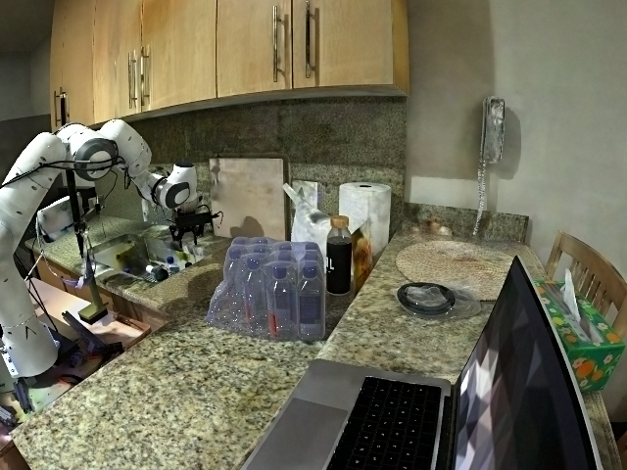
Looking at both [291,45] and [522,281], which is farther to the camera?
[291,45]

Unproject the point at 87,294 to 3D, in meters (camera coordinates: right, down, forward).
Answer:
(-1.012, 0.266, 1.194)

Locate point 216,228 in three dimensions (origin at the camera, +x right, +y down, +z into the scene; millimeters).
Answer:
(-449, -29, 1451)

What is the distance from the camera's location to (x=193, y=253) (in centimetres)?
134.4

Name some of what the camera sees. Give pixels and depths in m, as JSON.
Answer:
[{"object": "cabinet door", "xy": [250, 66], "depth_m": 0.855}, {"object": "dark bottle", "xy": [334, 283], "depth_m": 0.921}]

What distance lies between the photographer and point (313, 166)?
1.192m

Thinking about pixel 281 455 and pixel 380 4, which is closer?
pixel 281 455

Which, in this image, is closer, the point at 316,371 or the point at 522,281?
the point at 522,281

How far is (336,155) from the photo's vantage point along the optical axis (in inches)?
44.90

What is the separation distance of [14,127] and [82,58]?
1.183m

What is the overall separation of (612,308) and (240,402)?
1344 mm

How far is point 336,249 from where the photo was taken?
886 millimetres

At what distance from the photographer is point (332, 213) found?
1.218 metres

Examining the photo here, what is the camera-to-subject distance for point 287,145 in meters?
1.207

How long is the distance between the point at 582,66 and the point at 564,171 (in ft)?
1.228

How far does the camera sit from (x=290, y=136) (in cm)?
119.1

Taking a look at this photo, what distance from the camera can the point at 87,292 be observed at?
1188mm

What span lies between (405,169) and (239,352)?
0.776 meters
